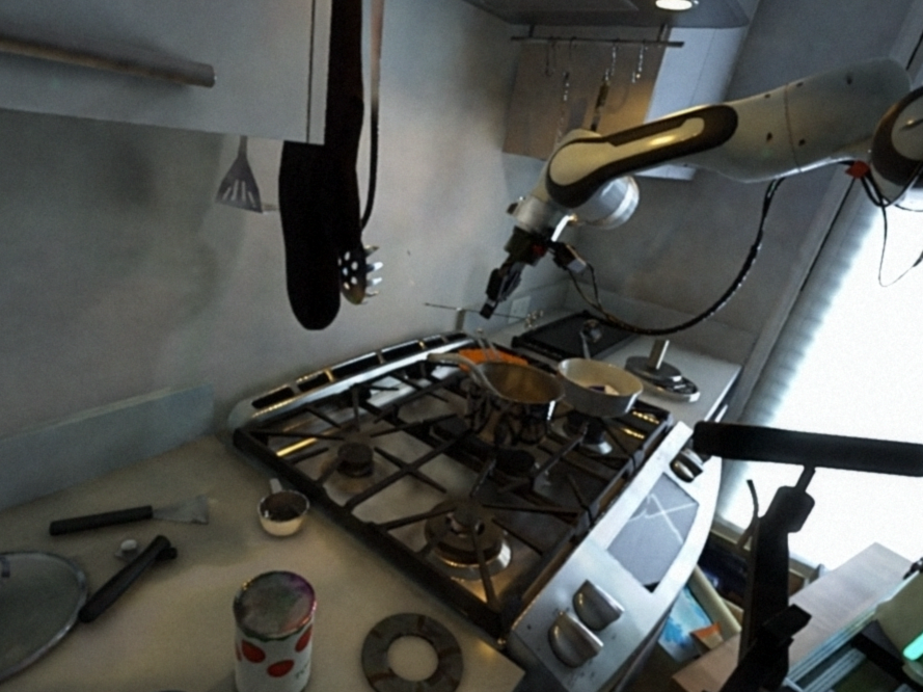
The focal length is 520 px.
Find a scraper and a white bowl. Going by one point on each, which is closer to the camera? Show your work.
Scraper: at (198, 512), depth ≈ 73.2 cm
White bowl: at (609, 375), depth ≈ 117.9 cm
Comparison: 73.2 < 117.9
Closer to the camera: scraper
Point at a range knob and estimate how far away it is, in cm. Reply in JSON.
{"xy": [600, 606], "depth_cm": 63.9}
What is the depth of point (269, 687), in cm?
48.8
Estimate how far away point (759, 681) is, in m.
0.33
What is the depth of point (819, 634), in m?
0.72
